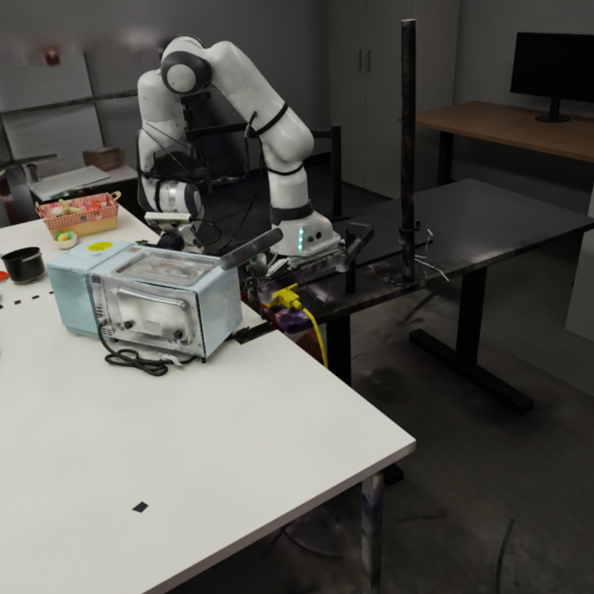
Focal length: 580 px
Operator: I want to know how far the light blue breakfast maker at x=179, y=313 is from the camera. [metres]
Robot: 1.30 metres
Operator: How much distance separates the camera from the black power cord at x=158, y=363, in metres?
Robot: 1.35 metres
Operator: Estimate, in the real 3D scene, the distance from the black pot at x=14, y=264 to the black power cord at x=158, y=363. [metres]
Robot: 0.73 metres
Operator: Depth reading at the black pot at x=14, y=264, in metres?
Robot: 1.76 metres
